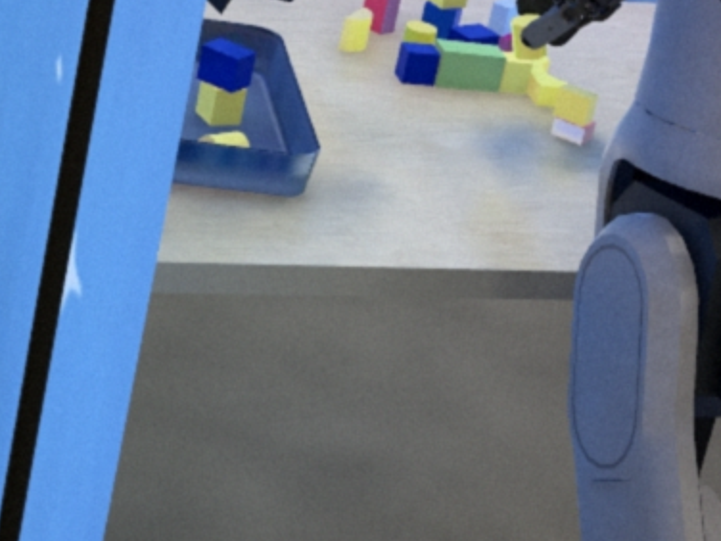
Q: depth from camera for the small yellow block at (520, 68)
Roughly is fine.
A: 8 feet
Q: Pixel (691, 390) and the green rectangular block at (459, 60): which of them is farther from the lens?
A: the green rectangular block at (459, 60)
Q: Depth ordering question: pixel (321, 329) in front of the blue block at (411, 56) relative to the camera?
A: no
Q: What's the straight distance from the small yellow block at (520, 68) over to pixel (296, 87)? Roughly is fine.
A: 1 foot
Q: How far is the dark blue cube at (219, 70) from me, looking through this camera? Roughly is fine.
A: 8 feet
Q: Roughly how far is the blue block at (411, 56) from pixel (714, 522) in the actual scene? Roughly is fine.
A: 2 feet
Q: Tell me which of pixel (714, 522) and the yellow half cylinder at (357, 27) is more distant from the lens.
A: the yellow half cylinder at (357, 27)
Q: What is the depth value of pixel (296, 87)? Roughly is fine.
A: 8 feet
